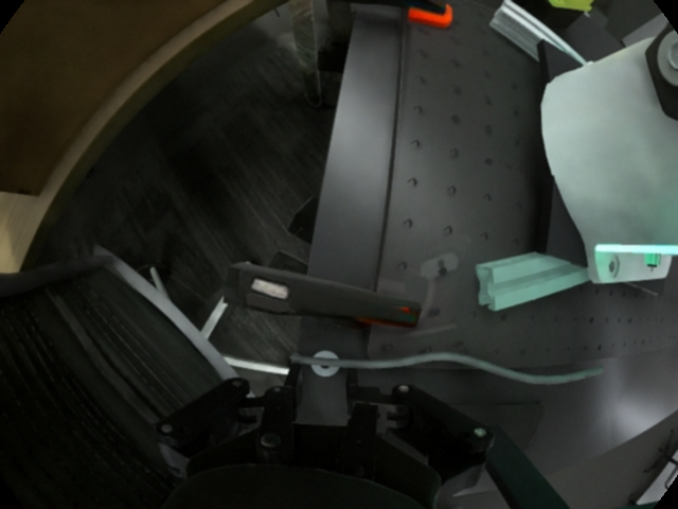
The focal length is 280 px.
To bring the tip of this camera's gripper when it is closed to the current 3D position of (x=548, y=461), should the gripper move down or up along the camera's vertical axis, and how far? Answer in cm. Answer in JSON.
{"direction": "down", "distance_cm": 15.4}

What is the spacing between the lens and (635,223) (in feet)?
0.292

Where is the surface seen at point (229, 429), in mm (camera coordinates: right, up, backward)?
(-53, -84, -108)

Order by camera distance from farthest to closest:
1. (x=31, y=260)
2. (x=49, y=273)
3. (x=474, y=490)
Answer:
1. (x=49, y=273)
2. (x=31, y=260)
3. (x=474, y=490)

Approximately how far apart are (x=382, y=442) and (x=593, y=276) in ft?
0.563

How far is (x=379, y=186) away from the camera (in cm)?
17.5

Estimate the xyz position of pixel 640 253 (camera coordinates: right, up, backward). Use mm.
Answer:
(240, 0, -127)

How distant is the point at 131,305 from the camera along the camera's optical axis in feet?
1.310

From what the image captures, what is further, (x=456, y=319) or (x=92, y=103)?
(x=92, y=103)

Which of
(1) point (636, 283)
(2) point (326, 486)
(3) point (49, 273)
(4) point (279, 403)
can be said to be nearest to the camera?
(2) point (326, 486)

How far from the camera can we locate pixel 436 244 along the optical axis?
0.531ft

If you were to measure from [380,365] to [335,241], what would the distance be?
0.082 m

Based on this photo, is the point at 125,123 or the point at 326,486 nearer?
the point at 326,486

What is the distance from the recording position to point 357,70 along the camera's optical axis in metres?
0.171

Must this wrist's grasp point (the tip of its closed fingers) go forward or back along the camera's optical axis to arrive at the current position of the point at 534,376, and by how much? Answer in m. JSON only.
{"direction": "back", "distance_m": 0.043}

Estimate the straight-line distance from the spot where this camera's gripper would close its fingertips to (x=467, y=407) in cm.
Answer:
11.7

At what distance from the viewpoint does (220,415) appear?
102 millimetres

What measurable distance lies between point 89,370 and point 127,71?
1.314 ft

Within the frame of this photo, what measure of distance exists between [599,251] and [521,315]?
7.2cm

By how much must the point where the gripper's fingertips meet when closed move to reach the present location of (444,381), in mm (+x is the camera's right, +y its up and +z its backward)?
(87, -13, -7)

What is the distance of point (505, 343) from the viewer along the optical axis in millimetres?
164

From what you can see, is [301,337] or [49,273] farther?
[49,273]

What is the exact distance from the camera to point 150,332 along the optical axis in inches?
15.56

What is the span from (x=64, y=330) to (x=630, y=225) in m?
0.622

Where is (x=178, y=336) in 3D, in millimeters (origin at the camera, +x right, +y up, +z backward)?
(-287, -147, -427)

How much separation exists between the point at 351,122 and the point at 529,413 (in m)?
0.282

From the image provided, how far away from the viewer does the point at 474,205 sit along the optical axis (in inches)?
6.34
